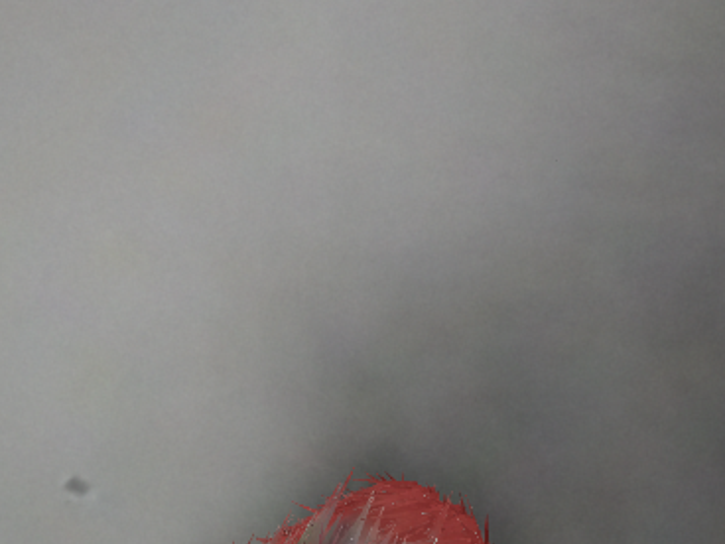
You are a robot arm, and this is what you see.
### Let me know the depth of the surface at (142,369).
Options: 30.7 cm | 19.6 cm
19.6 cm

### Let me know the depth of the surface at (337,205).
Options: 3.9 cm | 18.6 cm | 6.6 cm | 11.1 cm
18.6 cm

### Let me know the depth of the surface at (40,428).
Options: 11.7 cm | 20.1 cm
20.1 cm

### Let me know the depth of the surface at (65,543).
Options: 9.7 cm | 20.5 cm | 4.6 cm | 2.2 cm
20.5 cm

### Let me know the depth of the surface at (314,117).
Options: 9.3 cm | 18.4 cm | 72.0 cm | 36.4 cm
18.4 cm

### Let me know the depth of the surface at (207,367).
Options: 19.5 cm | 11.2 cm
19.5 cm

